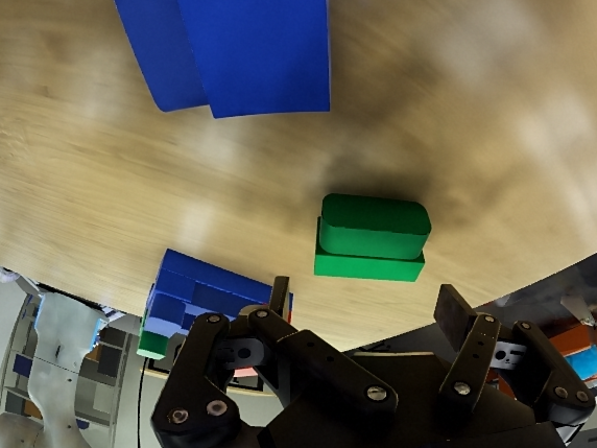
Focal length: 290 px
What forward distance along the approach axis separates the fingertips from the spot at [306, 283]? 0.09 metres
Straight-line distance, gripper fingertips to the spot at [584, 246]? 0.21 metres
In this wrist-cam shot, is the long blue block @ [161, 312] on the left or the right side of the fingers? left
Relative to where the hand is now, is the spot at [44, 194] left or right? left
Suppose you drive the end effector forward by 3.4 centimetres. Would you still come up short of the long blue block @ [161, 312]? no
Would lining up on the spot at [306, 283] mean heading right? no
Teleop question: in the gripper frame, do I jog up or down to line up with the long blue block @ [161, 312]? down
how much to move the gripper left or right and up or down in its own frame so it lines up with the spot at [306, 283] left: 0.04 metres, down: 0.04 metres
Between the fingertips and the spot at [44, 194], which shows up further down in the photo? the fingertips
